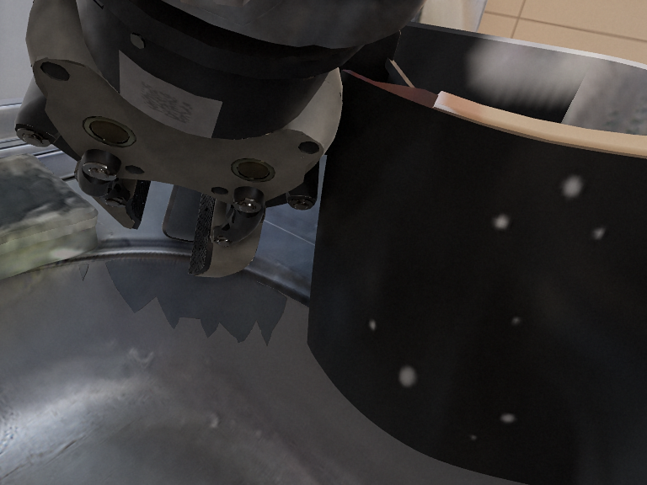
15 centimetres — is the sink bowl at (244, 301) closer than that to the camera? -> no
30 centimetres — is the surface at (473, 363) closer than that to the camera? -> yes
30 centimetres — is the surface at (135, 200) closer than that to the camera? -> yes
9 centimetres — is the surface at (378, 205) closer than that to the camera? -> no
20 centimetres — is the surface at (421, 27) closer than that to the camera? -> no
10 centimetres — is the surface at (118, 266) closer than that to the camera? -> no
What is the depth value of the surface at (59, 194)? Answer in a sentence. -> Along the camera's viewing axis, the surface at (59, 194) is 22.7 centimetres out.
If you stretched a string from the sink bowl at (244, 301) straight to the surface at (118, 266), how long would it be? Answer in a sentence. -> The estimated distance from the surface at (118, 266) to the sink bowl at (244, 301) is 7.1 centimetres.
